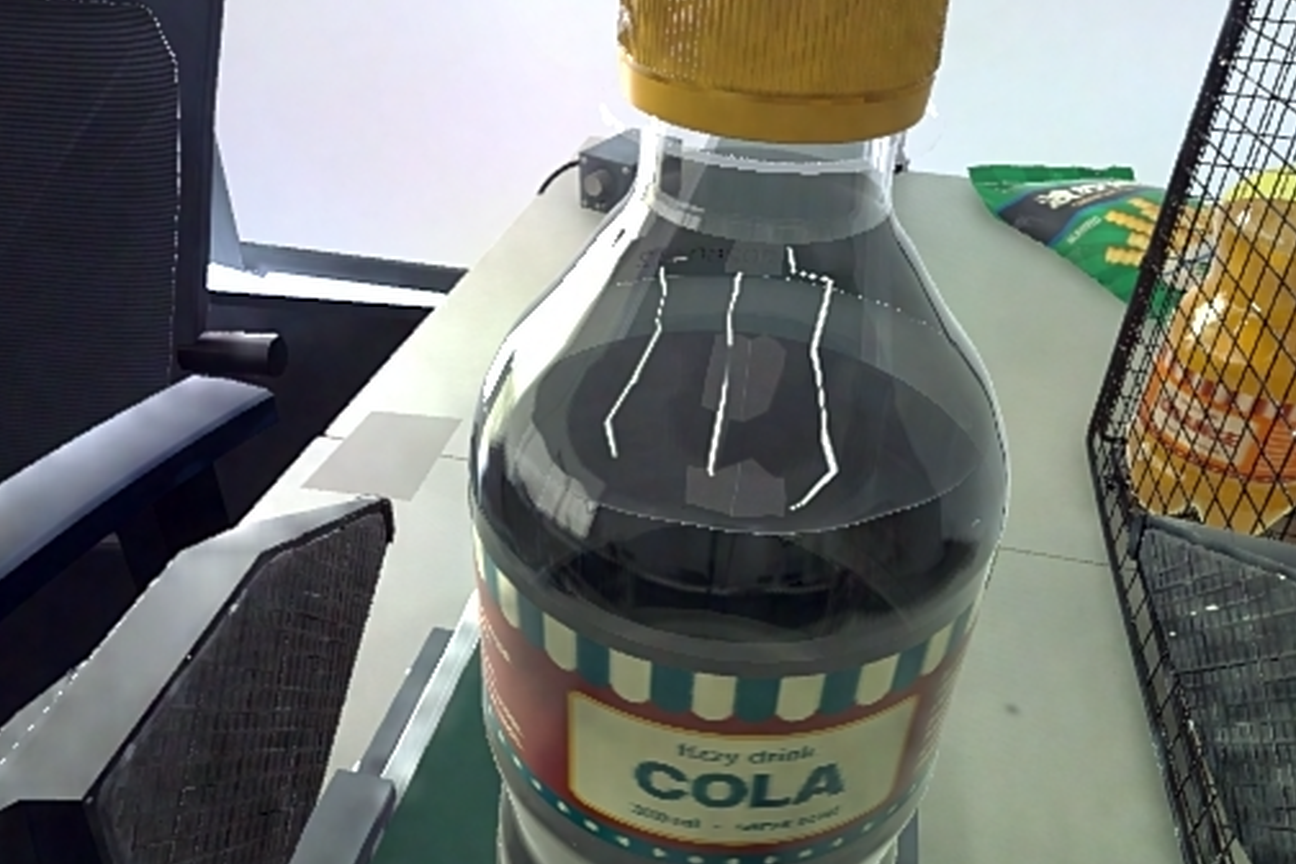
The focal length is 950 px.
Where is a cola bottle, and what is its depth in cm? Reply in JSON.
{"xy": [808, 621], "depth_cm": 8.4}
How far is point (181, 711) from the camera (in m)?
0.07
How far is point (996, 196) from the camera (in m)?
0.61
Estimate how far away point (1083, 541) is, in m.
0.35
